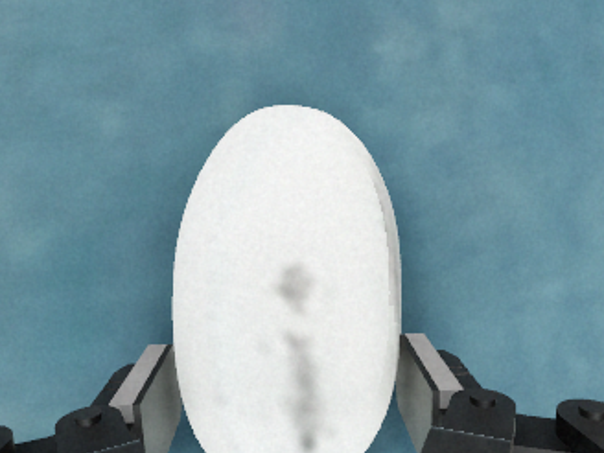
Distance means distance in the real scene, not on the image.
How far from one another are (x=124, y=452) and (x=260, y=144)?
0.079 m

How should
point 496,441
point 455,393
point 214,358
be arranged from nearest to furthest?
point 496,441 < point 455,393 < point 214,358

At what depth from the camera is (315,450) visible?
0.128 m

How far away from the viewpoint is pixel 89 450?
3.57 inches

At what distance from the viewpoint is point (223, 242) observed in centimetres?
12.8

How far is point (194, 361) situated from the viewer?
13.1 centimetres

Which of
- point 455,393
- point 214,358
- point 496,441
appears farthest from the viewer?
point 214,358

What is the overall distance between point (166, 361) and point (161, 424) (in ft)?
0.051

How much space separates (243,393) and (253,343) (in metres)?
0.012

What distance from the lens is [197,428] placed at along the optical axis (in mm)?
135

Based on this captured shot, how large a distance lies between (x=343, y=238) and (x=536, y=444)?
0.059m

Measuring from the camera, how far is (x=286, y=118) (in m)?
0.141

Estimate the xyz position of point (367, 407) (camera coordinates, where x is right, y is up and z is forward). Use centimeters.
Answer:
(1.6, -4.5, 13.1)

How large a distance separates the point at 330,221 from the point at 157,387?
0.056 m

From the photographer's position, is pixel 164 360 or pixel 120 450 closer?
pixel 120 450

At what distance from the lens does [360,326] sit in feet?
0.420

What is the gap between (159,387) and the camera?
125mm

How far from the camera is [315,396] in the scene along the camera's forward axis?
12.5 centimetres

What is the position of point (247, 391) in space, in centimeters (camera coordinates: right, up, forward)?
(-1.3, -3.9, 12.6)

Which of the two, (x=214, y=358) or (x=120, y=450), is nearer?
(x=120, y=450)

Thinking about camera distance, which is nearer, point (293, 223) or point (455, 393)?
point (455, 393)

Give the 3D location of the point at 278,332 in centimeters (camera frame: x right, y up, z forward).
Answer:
(-0.5, -2.5, 12.5)
